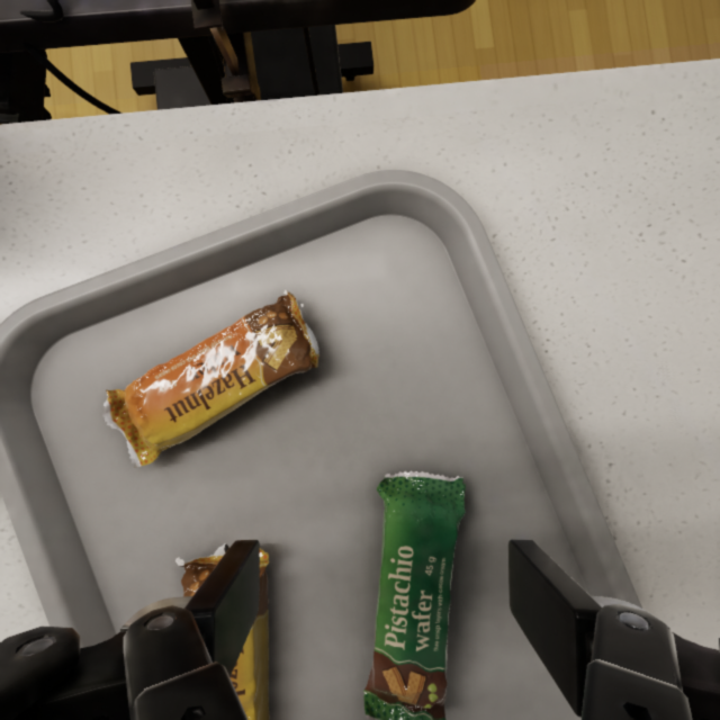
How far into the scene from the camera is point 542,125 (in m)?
0.250

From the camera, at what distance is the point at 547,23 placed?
3.748 feet

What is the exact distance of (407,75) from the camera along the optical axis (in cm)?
112.5

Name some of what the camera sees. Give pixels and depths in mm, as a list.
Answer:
- orange packet [187, 398]: 208 mm
- green packet [388, 692]: 205 mm

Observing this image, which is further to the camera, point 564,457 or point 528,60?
point 528,60

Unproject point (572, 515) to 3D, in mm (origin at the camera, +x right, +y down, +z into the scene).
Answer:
(123, 90, 227)

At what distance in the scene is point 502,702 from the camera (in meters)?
0.231

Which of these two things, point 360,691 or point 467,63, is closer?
point 360,691

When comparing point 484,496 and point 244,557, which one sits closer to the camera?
point 244,557

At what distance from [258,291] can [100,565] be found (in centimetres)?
18.4

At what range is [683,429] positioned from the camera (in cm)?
24.3

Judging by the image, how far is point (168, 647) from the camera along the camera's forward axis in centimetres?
6.7

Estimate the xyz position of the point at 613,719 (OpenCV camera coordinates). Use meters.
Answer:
(0.031, 0.044, 0.048)

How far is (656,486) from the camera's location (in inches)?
9.50

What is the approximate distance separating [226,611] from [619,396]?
0.813ft

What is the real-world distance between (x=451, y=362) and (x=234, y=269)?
14.3 cm

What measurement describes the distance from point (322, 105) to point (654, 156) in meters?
0.214

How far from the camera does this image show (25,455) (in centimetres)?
22.1
